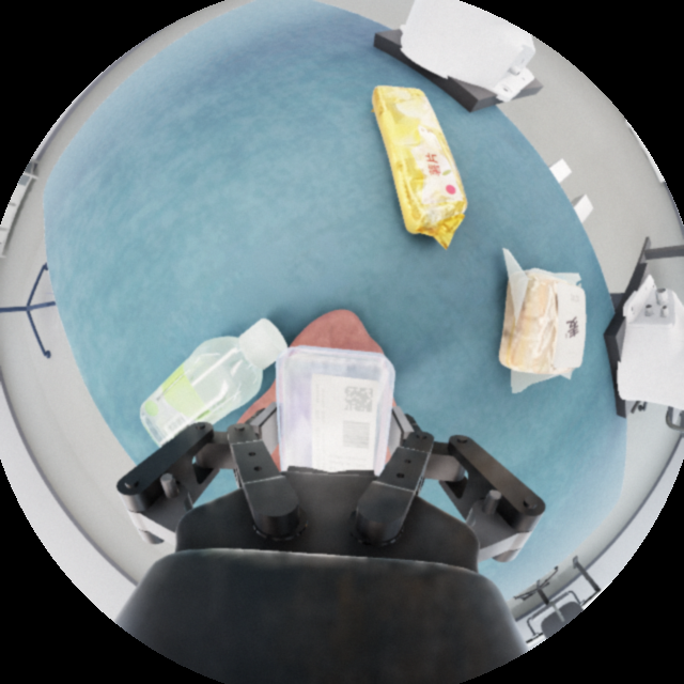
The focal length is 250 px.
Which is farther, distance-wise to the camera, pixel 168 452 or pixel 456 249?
pixel 456 249

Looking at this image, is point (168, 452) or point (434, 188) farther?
point (434, 188)

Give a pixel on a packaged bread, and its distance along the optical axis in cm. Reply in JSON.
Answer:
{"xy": [557, 319], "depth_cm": 14.9}

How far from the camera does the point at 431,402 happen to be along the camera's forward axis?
213 mm

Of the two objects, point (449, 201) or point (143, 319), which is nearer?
point (449, 201)

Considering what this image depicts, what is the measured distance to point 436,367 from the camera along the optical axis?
209mm

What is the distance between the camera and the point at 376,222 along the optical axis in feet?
0.640

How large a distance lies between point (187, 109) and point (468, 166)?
1.143 feet

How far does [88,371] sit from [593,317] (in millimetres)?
677

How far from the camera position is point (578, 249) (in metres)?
0.192

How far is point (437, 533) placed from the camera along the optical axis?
1.89 inches

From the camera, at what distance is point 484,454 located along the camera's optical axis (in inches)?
3.28

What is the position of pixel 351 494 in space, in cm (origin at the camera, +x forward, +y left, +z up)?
(6.7, -0.3, -4.7)

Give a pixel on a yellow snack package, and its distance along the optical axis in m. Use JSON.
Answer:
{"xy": [433, 187], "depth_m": 0.161}

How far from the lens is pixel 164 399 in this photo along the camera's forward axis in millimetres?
159

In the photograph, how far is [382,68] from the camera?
0.551ft

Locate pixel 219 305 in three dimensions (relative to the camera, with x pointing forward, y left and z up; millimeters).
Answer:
(204, 110, 33)

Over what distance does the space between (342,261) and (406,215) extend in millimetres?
65

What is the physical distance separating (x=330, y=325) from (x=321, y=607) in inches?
7.08
